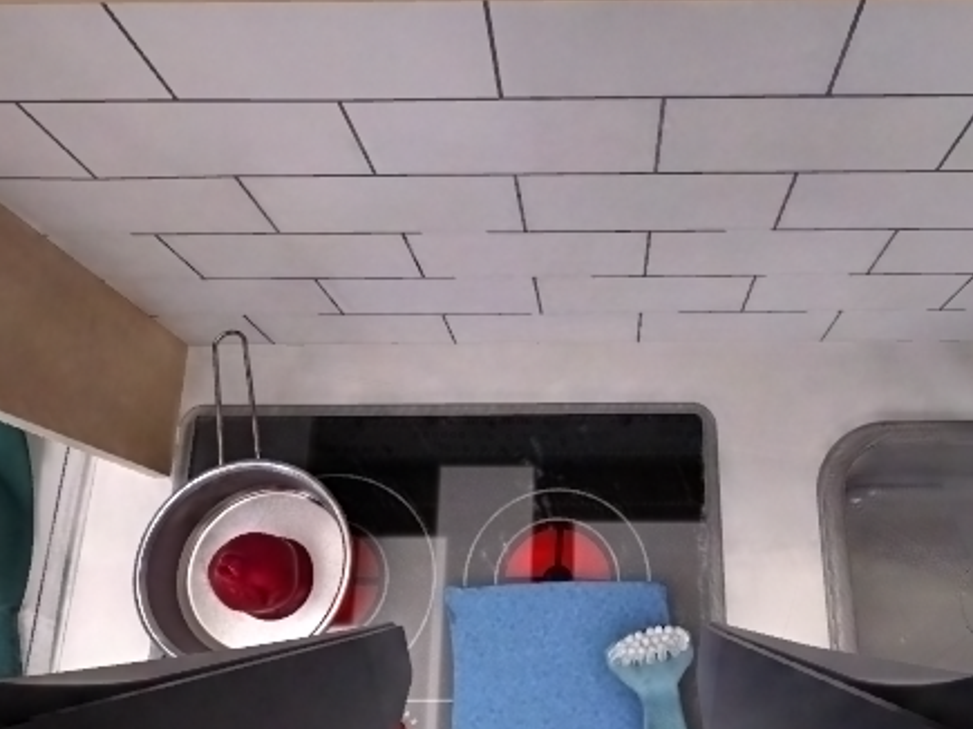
Is the gripper more to the left than the blue cloth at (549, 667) is?
a. No b. Yes
a.
Is the silver metal pot at (157, 580) to the gripper's left or to its right?
a. left b. right
a.
Which direction and how far sideways to align the fingertips with the spot at pixel (414, 470)?
a. left: 3.5 in b. right: 3.5 in
a.
How far is the spot at pixel (278, 443) from the end of the gripper fingers?
a. 12.6 in b. 55.3 in c. 26.4 in d. 115.9 in
a.
